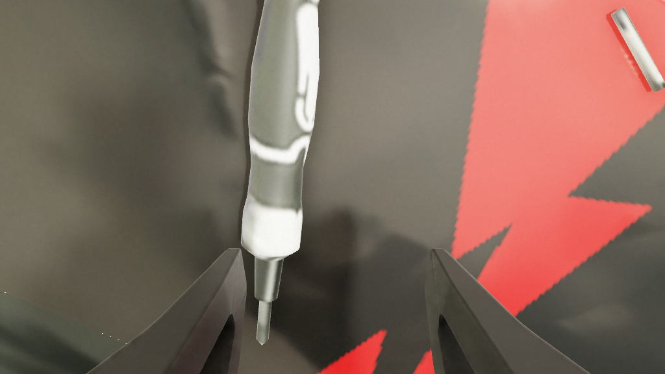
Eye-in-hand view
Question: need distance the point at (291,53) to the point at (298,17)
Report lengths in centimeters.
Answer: 1.0 cm

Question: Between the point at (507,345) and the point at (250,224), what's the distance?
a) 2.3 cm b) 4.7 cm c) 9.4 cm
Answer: c

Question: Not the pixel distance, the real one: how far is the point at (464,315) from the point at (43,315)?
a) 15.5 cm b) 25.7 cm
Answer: a

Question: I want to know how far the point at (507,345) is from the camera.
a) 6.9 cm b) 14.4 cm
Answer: a

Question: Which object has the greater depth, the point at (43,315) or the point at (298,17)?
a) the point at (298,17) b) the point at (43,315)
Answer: b

